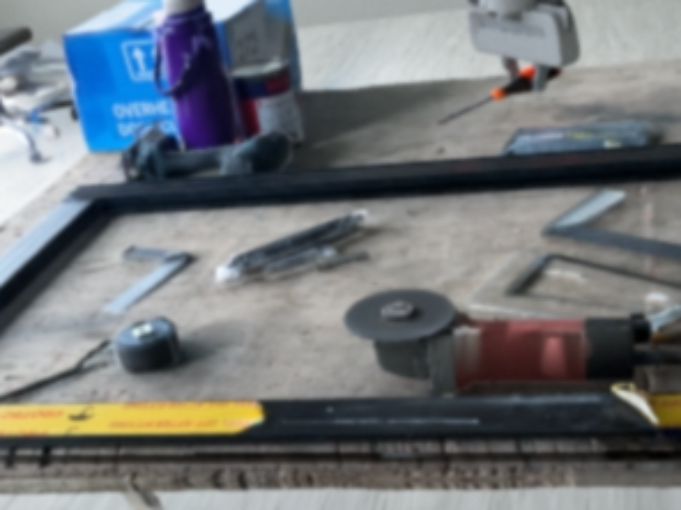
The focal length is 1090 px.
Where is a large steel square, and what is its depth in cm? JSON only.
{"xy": [594, 210], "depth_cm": 128.0}
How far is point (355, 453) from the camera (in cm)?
90.3
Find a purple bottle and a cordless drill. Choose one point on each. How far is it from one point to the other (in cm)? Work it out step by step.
Purple bottle: pixel (203, 125), depth: about 164.3 cm
Cordless drill: pixel (164, 150), depth: about 161.1 cm
Difference across the image: about 6.8 cm
Depth difference = 164.3 - 161.1 = 3.2 cm
Straight-line distance = sqrt(difference across the image^2 + depth difference^2) = sqrt(6.8^2 + 3.2^2) = 7.5 cm
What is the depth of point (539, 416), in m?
0.873
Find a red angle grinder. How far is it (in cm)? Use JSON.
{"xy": [456, 354], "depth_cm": 95.5}
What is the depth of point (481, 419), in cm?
88.3
